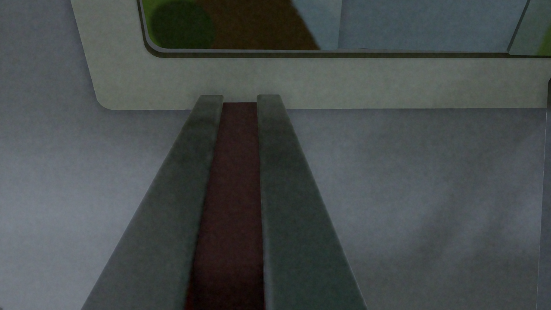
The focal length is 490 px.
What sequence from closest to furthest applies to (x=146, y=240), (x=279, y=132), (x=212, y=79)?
(x=146, y=240)
(x=279, y=132)
(x=212, y=79)

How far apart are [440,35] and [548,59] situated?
2.0 centimetres

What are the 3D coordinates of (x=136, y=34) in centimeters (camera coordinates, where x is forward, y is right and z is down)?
(7.4, -2.1, -1.8)

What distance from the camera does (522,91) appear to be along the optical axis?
0.276 ft

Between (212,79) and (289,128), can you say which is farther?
(212,79)

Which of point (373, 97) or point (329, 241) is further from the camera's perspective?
point (373, 97)

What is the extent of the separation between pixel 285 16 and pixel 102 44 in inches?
1.11

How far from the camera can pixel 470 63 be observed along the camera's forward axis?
8.0 centimetres

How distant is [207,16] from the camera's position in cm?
7.1

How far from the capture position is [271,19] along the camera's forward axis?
0.235ft

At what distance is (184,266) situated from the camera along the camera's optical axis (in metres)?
0.03

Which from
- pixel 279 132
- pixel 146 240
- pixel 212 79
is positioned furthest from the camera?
pixel 212 79

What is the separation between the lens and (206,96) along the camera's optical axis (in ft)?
0.23

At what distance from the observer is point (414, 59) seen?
7.9 centimetres

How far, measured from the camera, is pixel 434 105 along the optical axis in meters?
0.09

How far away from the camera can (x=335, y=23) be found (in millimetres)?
72

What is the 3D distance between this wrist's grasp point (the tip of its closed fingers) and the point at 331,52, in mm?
24

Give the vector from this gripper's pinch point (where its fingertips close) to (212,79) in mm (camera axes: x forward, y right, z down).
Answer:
(4, -5, -15)

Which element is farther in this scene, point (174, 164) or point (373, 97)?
point (373, 97)

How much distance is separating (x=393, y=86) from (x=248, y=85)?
0.02 metres

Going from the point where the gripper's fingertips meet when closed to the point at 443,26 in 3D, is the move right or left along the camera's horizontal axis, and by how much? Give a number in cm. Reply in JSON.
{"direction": "right", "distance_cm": 3.1}

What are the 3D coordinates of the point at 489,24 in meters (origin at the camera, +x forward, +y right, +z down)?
(0.075, 0.033, -0.020)

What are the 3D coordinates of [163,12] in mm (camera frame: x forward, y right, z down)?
(71, -16, -21)

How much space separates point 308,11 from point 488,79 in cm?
3.4

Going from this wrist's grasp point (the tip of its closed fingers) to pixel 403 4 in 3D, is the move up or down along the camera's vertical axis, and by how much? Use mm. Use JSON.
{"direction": "up", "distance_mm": 25}

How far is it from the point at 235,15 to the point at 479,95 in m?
0.04
